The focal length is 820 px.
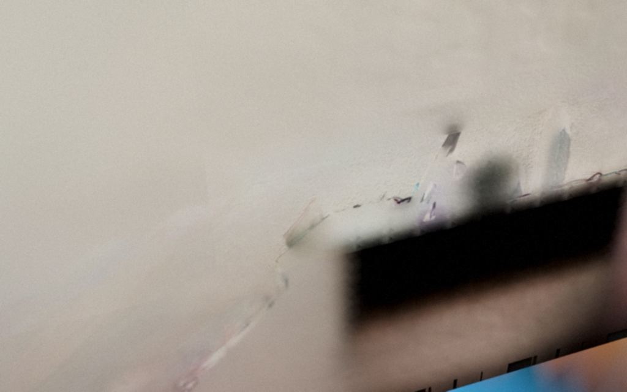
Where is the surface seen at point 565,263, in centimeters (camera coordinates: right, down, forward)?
(82.8, 22.0, 269.6)

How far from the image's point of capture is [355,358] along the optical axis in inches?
102.51

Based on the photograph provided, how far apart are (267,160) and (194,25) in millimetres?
415

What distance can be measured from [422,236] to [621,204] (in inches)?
27.93

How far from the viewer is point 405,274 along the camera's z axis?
2.469 m

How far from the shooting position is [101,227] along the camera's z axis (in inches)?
79.43

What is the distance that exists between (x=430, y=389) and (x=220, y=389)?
771 mm

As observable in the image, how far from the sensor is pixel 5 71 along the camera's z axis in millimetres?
1727

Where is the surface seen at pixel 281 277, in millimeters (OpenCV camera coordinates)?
(-89, 228, 2308)

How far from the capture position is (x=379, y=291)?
97.37 inches

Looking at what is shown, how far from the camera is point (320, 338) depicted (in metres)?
2.498

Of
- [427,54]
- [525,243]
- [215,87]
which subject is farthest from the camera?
[525,243]

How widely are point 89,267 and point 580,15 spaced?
4.693 ft

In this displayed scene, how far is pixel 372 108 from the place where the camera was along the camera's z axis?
2.096m

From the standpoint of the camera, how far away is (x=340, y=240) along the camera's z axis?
2.307 meters

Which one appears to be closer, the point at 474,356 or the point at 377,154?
the point at 377,154

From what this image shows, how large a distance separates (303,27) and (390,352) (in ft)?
3.915

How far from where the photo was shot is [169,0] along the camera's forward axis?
1763mm

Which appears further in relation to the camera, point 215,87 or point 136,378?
point 136,378

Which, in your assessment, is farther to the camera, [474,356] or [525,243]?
[474,356]

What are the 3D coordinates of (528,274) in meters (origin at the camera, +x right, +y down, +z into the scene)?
(0.699, 0.256, 2.665)

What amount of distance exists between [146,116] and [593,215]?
4.875 ft

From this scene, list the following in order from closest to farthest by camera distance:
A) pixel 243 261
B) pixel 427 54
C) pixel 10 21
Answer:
1. pixel 10 21
2. pixel 427 54
3. pixel 243 261
